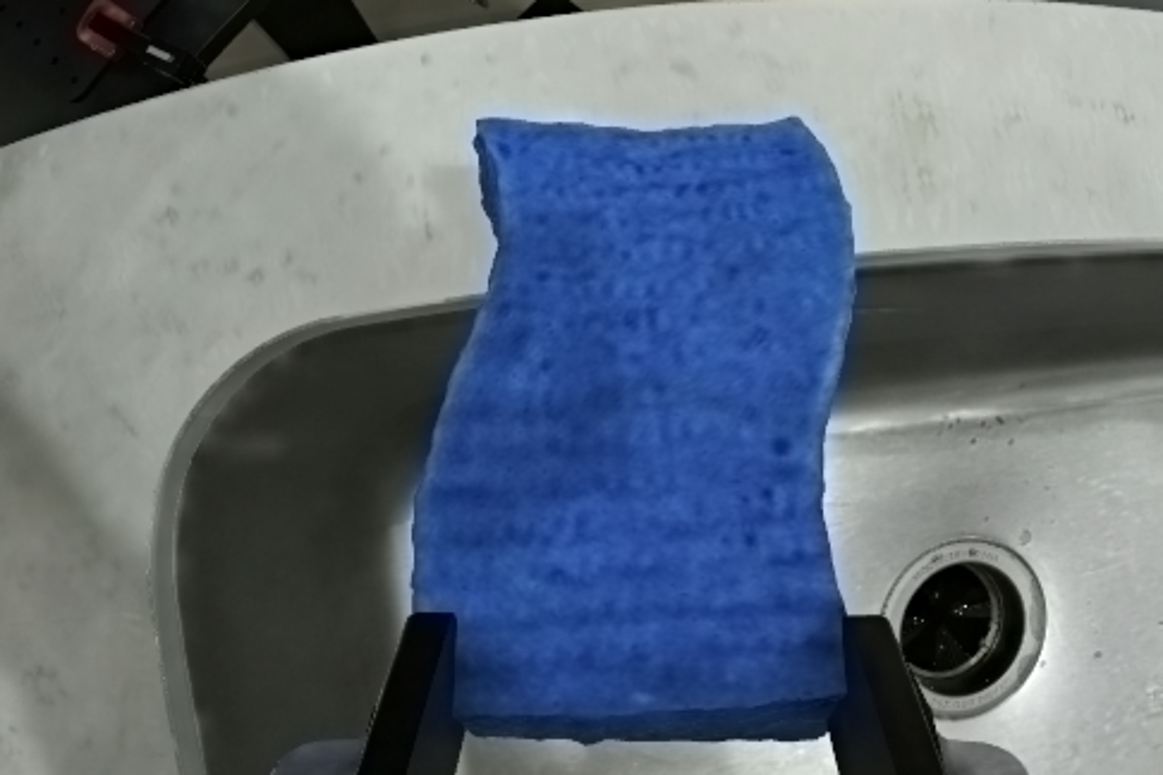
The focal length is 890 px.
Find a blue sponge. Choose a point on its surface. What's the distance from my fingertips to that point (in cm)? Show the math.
Where the fingertips would meet: at (646, 647), depth ≈ 13.7 cm
Blue sponge: at (666, 379), depth ≈ 14.5 cm
Ahead = object depth - fingertip depth = 14.5 - 13.7 = 0.8 cm
Right of the fingertips ≈ 0.3 cm
Down from the fingertips ≈ -4.3 cm
Total distance = √(ahead² + right² + down²) = √(0.8² + 0.3² + (-4.3)²) = 4.4 cm
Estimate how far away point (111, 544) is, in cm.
27.6
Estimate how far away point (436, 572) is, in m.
0.133
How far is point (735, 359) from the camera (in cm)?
14.5
